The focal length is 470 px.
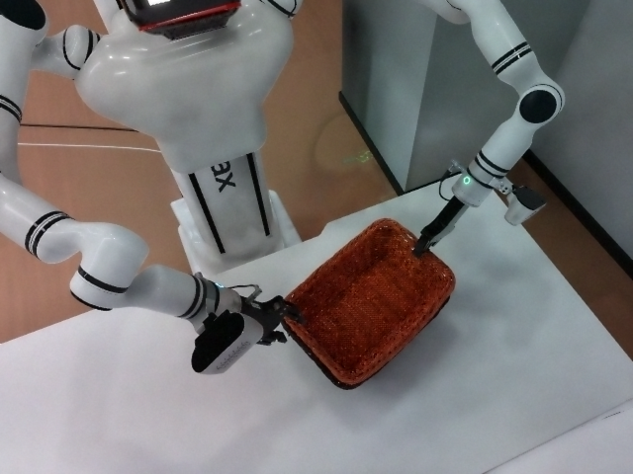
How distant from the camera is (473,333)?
0.955 metres

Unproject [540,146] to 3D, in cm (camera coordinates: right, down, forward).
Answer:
(97.1, -39.2, 204.3)

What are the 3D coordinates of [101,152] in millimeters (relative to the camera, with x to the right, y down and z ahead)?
(-1051, -413, 2302)

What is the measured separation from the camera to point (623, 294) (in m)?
1.778

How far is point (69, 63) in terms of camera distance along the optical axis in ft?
2.323

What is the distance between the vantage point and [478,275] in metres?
1.026

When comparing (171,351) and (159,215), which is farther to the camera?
(159,215)

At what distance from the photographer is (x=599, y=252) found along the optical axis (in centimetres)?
188.1

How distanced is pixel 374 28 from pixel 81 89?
51.87 inches

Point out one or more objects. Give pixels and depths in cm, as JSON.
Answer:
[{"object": "orange basket", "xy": [424, 306], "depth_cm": 90.7}]

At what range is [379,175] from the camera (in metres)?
2.147

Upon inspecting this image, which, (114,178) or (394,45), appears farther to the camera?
(114,178)

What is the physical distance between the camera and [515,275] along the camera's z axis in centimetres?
102.2

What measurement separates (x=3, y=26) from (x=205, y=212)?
711mm

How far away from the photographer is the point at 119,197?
7.037 feet

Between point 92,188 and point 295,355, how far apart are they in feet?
5.421

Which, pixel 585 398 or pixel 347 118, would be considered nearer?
pixel 585 398

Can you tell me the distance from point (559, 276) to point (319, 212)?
1165 mm
